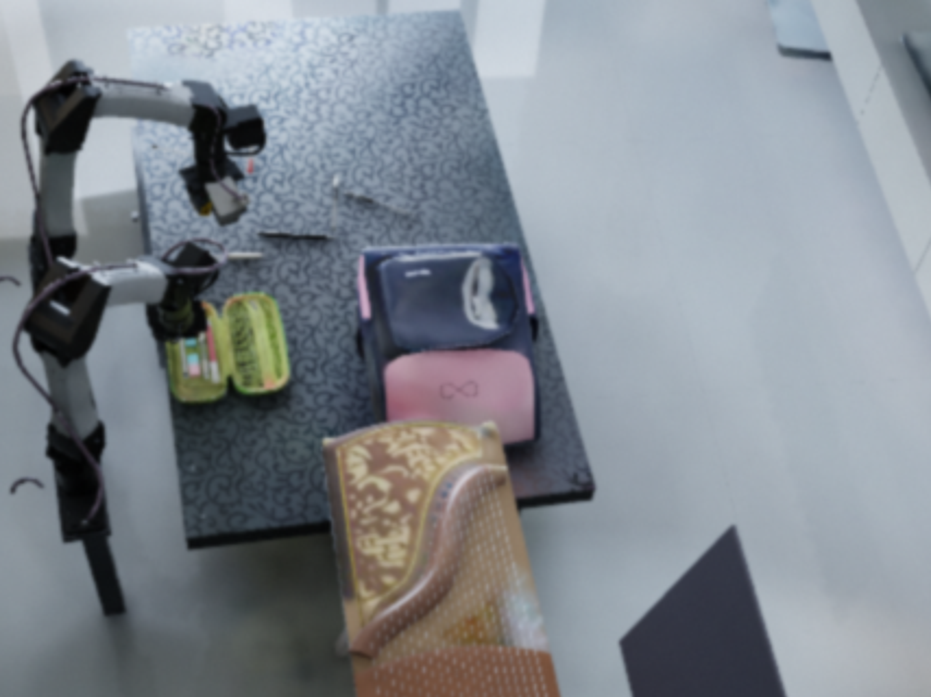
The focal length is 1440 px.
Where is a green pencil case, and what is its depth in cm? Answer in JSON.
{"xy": [258, 360], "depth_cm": 262.2}
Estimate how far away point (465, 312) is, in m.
2.524
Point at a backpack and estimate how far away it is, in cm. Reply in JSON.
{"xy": [426, 356], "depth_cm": 248.8}
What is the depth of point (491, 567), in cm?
225.4
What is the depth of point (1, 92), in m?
3.529
